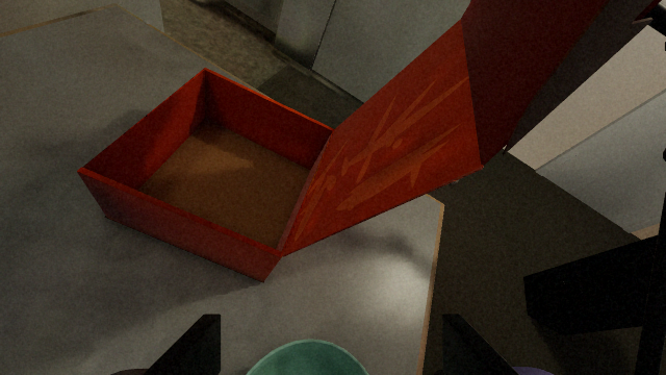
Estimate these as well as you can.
1. From the camera's point of view, is the point at <337, 23> more than 1 meter away? Reply YES or NO.
YES
2. Is the point at <472, 308> further away from the camera than the point at <373, 35>? Reply YES or NO.
NO
3. What's the depth of the point at <380, 28> in this frame?
Depth: 1.62 meters.
4. What's the range from the camera to the point at <262, 249>?
Its depth is about 0.27 meters.
5. the depth at the point at <333, 181>?
0.28 meters or so.
6. In this picture, how far from the camera is the point at <204, 125>?
About 0.44 meters from the camera.
